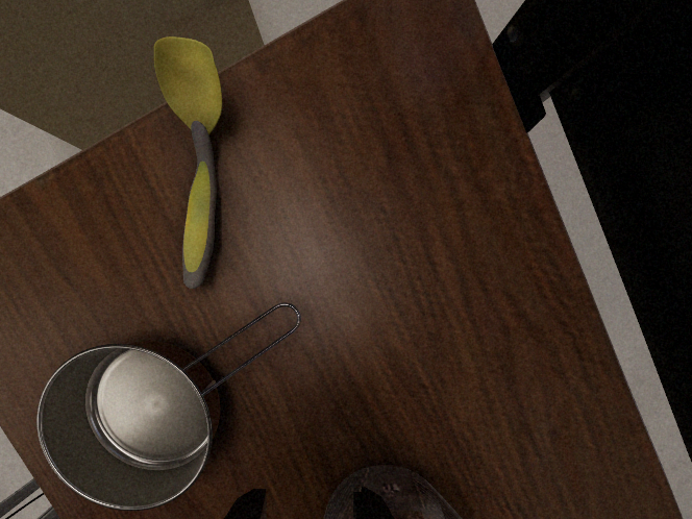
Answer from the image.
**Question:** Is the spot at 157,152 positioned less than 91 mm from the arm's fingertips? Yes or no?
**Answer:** no

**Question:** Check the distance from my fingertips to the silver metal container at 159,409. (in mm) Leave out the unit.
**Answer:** 123

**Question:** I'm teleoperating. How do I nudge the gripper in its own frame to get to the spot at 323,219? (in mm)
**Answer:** right 7; up 132; forward 66

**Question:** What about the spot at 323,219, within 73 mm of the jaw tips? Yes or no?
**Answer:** no

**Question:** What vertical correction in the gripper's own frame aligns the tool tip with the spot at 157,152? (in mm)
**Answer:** up 173

